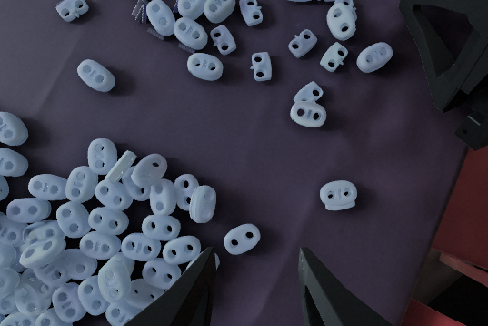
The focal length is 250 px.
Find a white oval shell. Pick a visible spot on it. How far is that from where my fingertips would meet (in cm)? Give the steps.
Where the fingertips would meet: at (257, 258), depth ~ 10.8 cm
White oval shell: at (234, 233), depth ~ 15.0 cm
Forward = object depth - fingertip depth = 15.0 - 10.8 = 4.2 cm
Right of the fingertips ~ -1.4 cm
Down from the fingertips ~ 0.1 cm
Straight-line distance = sqrt(forward**2 + right**2 + down**2) = sqrt(4.2**2 + (-1.4)**2 + 0.1**2) = 4.4 cm
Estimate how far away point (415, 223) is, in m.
0.159
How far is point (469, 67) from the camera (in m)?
0.121
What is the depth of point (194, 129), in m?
0.161
